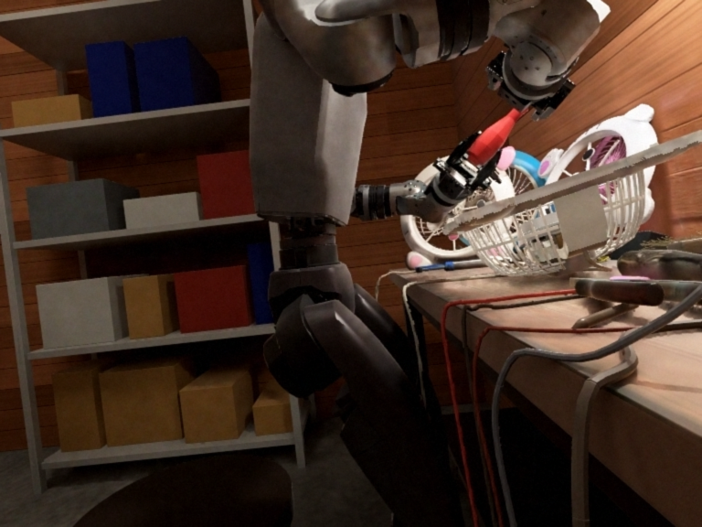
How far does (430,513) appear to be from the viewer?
0.450 metres

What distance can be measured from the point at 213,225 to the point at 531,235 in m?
1.271

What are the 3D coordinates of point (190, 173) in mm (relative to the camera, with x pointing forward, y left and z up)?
(1927, 763, 428)

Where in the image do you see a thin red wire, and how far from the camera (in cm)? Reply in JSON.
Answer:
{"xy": [559, 331], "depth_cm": 22.0}

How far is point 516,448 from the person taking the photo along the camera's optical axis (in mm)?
995

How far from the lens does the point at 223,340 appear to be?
6.363 feet

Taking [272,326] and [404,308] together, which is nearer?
[404,308]

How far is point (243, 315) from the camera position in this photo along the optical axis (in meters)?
1.566

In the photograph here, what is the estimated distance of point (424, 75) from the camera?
6.200ft

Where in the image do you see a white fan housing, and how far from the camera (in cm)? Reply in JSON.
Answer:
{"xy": [566, 195], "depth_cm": 42.1}

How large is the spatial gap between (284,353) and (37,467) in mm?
1661

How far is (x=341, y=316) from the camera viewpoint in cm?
46.5

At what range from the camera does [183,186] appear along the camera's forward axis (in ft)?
6.329

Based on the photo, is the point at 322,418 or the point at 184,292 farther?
the point at 322,418

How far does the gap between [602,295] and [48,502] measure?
6.291 feet

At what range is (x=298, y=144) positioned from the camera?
51.1 centimetres

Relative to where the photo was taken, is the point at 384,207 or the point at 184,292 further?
the point at 184,292

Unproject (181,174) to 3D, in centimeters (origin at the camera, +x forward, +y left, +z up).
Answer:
(192.8, 80.7, 42.4)

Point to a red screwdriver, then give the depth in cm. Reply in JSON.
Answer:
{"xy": [487, 140], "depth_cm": 56.7}

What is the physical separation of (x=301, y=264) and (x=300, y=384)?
17.2cm
